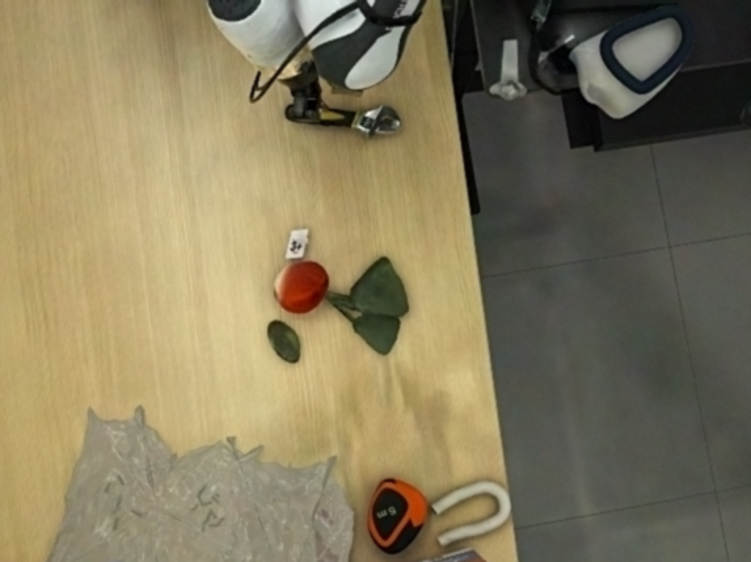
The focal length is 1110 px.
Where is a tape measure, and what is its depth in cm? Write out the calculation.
Location: (401, 516)
Edges: (378, 548), (410, 484)
Size in pixels = sqrt((410 - 378)**2 + (548 - 484)**2) = 72 px
True size ~ 9.9 cm
Distance from the camera = focal length * true size / size in pixels = 1110 * 9.9 / 72 = 152.6 cm
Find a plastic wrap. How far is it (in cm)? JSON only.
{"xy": [171, 527], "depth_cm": 156.0}
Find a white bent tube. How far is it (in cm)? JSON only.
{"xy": [446, 503], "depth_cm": 158.9}
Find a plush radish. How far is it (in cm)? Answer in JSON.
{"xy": [367, 295], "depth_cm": 161.4}
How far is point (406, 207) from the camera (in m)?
1.640
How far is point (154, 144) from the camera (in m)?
1.620
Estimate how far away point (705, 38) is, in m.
1.607
